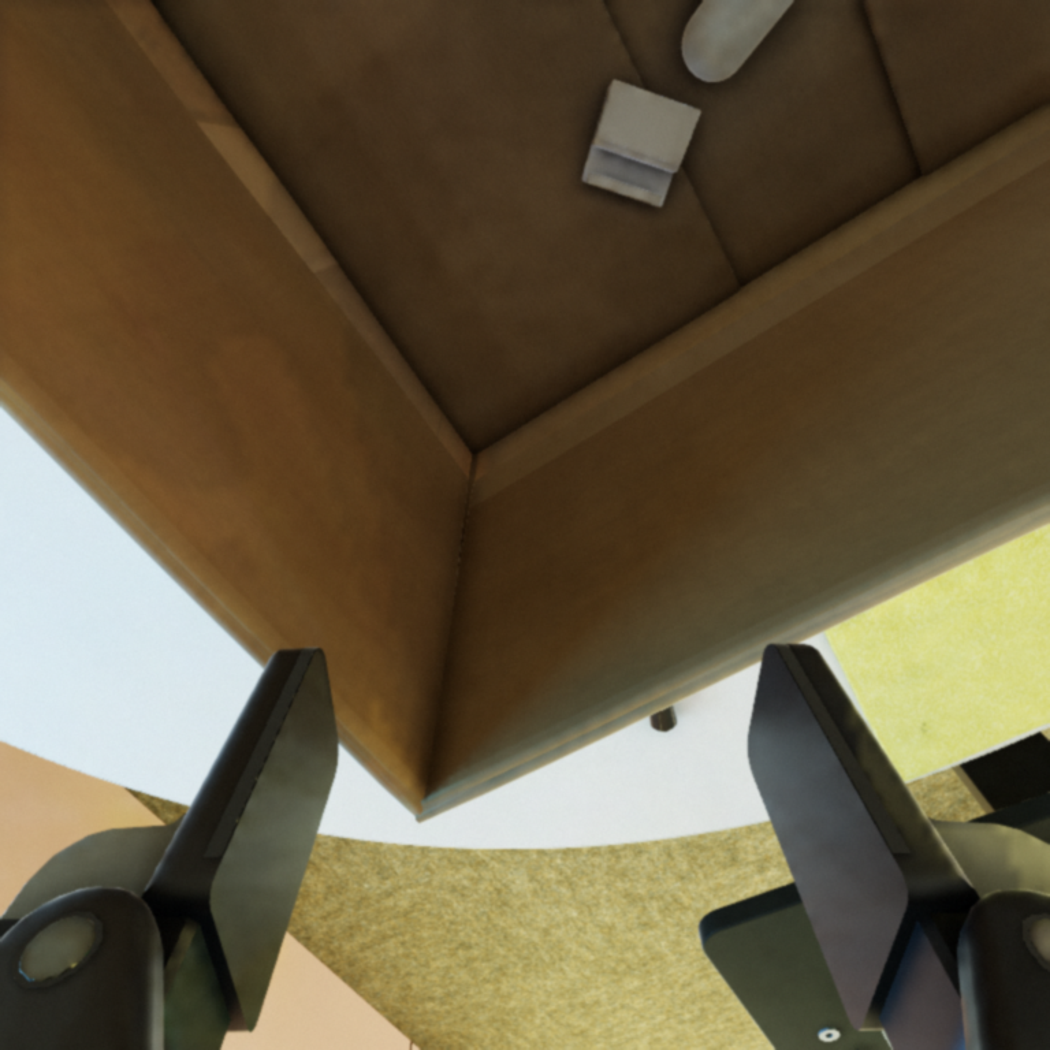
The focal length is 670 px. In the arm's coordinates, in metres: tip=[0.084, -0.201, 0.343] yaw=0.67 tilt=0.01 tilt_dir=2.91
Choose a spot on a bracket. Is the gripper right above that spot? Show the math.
Bracket: at (650, 136)
Spot straight below the gripper: (534, 334)
Offset right in the image ≈ 0.054 m
Offset up in the image ≈ 0.094 m
Image right, in the arm's axes = (cos(yaw), sin(yaw)) = (cos(0.67), sin(0.67)) = (0.784, 0.621)
Image up, in the arm's axes = (-sin(yaw), cos(yaw)) = (-0.621, 0.784)
Move = offset right × image right + offset up × image up = 0.054 × (0.784, 0.621) + 0.094 × (-0.621, 0.784) = (-0.016, 0.107) m
Target = tip + move = (0.084, -0.201) + (-0.016, 0.107) = (0.068, -0.094) m
Distance to move = √((-0.016)² + 0.107²) = 0.108 m
Lined up (within 0.02 m)? 0.108 ≥ 0.02, so no
